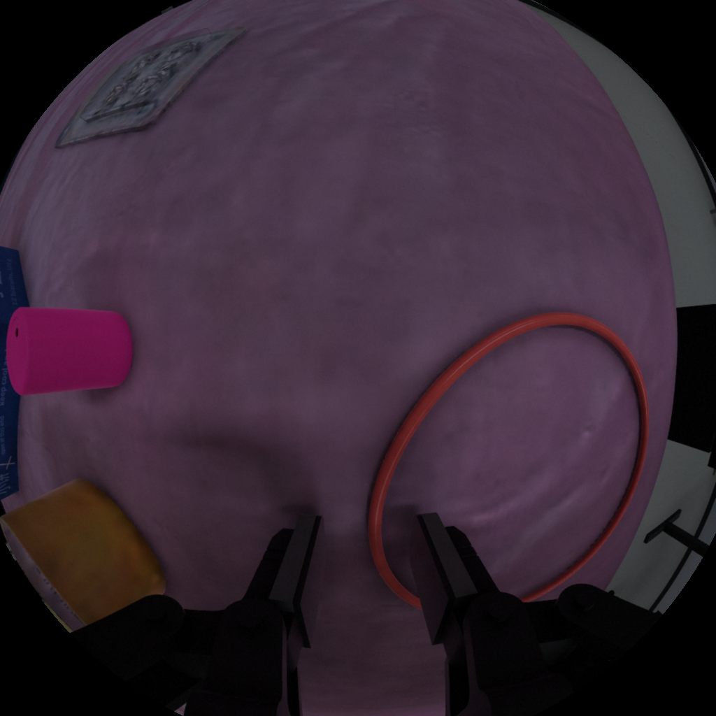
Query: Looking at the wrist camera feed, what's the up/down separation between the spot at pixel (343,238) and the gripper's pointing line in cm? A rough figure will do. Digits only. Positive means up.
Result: +9
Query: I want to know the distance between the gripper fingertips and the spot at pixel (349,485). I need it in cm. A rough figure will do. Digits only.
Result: 2
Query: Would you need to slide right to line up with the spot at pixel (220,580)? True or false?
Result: false
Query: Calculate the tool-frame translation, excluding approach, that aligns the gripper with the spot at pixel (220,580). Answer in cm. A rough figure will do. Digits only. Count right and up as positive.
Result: (-7, -5)
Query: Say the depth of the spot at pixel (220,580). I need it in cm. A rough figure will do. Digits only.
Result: 9
